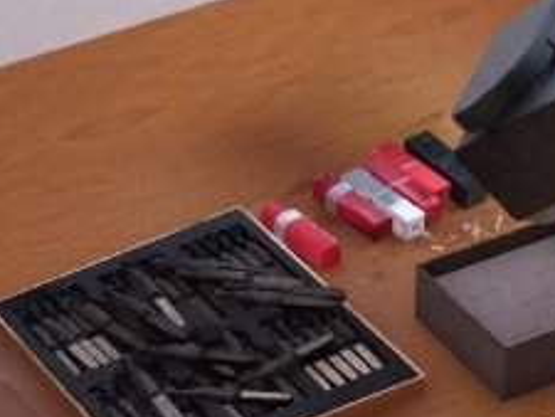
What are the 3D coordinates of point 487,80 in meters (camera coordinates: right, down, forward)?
(0.140, -0.086, 2.264)

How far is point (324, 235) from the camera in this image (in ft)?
8.365

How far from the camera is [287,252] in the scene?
8.336ft

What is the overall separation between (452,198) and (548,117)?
464 millimetres

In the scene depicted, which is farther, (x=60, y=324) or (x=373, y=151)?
(x=373, y=151)

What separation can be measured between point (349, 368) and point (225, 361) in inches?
3.57

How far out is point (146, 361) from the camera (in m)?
2.430

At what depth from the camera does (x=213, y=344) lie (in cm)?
245.2

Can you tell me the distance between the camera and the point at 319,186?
8.545ft

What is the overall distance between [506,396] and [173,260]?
283 mm

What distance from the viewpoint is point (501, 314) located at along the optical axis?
2.449m

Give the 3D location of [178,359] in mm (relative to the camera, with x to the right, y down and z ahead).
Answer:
(-70, 107, 2423)

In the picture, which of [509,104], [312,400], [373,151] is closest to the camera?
[509,104]

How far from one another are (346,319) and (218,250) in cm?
12.6

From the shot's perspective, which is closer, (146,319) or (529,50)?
(529,50)

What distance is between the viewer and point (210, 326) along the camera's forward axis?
2.463 meters

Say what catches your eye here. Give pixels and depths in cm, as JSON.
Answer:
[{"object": "open dark brown box", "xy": [492, 359], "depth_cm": 241.2}]

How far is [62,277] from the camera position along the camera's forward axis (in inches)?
98.96
